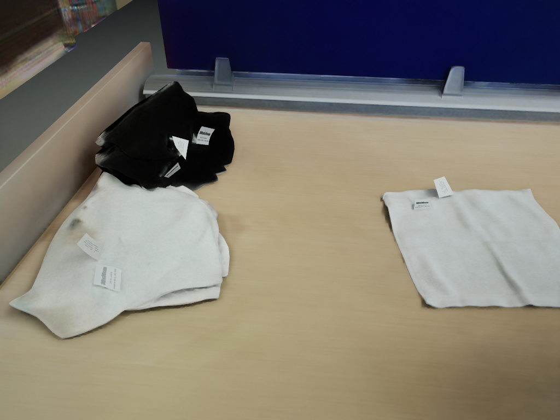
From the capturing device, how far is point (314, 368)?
627mm

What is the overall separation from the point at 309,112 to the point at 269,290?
25.64 inches

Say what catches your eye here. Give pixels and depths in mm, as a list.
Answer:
- white towel (138,267): 724 mm
- black towel (165,123): 944 mm

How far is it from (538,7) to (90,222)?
1065mm

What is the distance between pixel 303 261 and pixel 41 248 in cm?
45.2

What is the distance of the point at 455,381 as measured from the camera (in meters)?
0.612

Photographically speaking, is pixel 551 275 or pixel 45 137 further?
pixel 45 137

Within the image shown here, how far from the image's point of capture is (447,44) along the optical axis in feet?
3.770

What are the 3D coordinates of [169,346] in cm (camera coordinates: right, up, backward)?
(-15.2, -18.8, -65.6)

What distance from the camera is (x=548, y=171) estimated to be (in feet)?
3.352

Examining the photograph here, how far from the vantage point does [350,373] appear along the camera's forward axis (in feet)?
2.039

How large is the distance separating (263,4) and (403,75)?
390mm

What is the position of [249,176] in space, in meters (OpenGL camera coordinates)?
(-0.065, 0.070, -1.006)

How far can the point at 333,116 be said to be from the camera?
1244mm

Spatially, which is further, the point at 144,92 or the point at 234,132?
the point at 144,92

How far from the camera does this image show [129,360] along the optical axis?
638 mm

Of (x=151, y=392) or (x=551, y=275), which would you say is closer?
(x=151, y=392)

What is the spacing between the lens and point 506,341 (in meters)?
0.662
